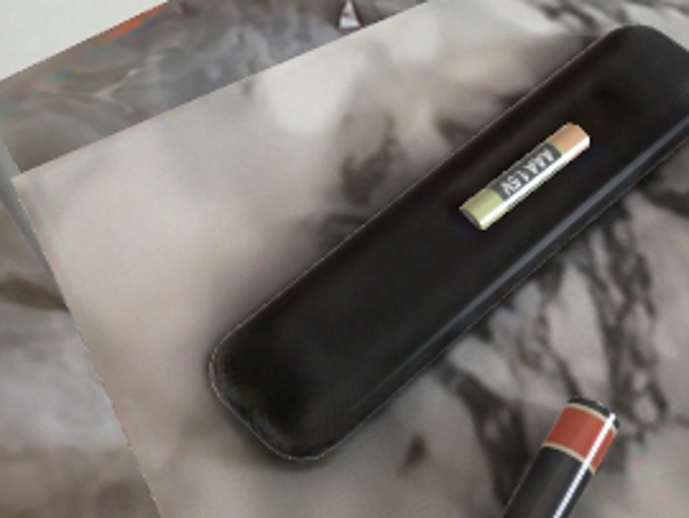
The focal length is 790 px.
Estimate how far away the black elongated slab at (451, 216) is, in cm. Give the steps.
Physical size ≈ 3.9 cm
Endpoints: (418, 179), (513, 287)
Apparent size = sqrt((513 - 418)^2 + (287 - 179)^2) = 144 px
Distance = focal length * physical size / apparent size = 790 * 3.9 / 144 = 21.4 cm
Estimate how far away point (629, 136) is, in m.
0.219
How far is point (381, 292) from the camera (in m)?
0.202
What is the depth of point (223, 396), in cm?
19.7
